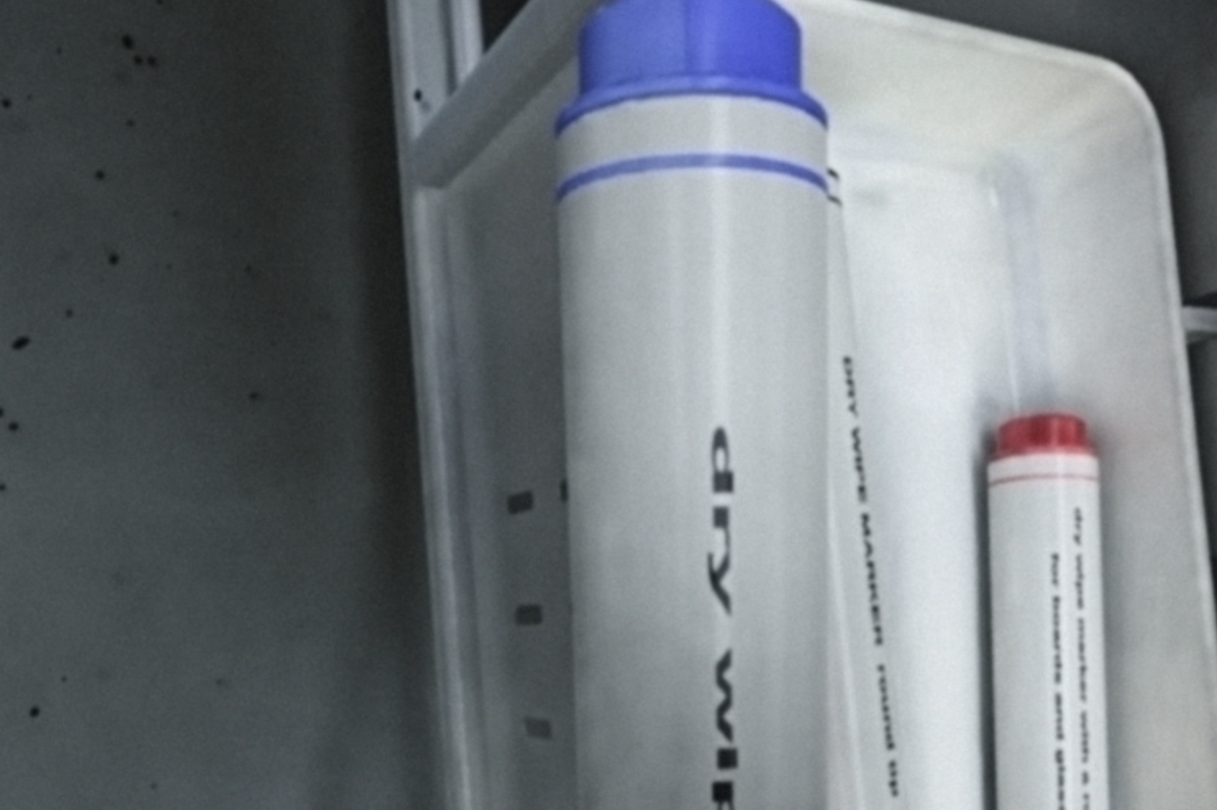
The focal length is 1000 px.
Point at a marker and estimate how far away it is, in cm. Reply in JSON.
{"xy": [729, 586], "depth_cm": 5.5}
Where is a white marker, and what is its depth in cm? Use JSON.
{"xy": [1052, 592], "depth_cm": 15.1}
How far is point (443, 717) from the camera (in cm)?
39.2
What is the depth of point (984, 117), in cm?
15.5
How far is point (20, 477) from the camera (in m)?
0.635
